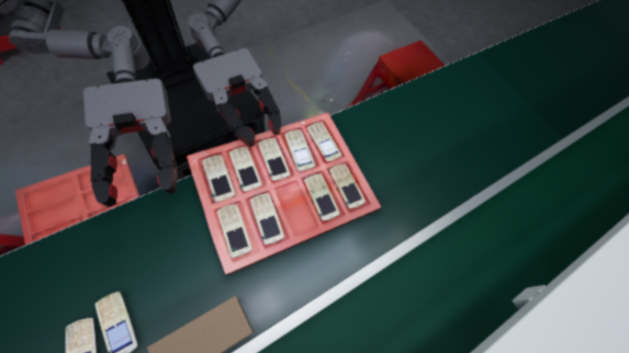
### Estimate the camera's range to the gold phone at pixel [112, 316]. I need it in metres. Format: JSON
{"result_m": 0.70}

### Could you check which is nearer to the camera, the surface at [493, 97] or the red slotted tray at pixel [290, 190]? Format: JSON
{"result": "red slotted tray at pixel [290, 190]"}

### Checking: how far is the surface at [574, 218] from the surface at [493, 97] in metres? Format: JSON
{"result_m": 0.48}

### Is it more than 0.8 metres from the camera to the surface at [8, 221]? Format: JSON
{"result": true}

### So how much further back is the surface at [283, 22] than the surface at [576, 66], then in metres? Format: JSON
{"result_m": 1.01}

### Work out how far the surface at [574, 218] is from the camera's viewpoint. I need it in metres. Format: JSON
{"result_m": 0.95}

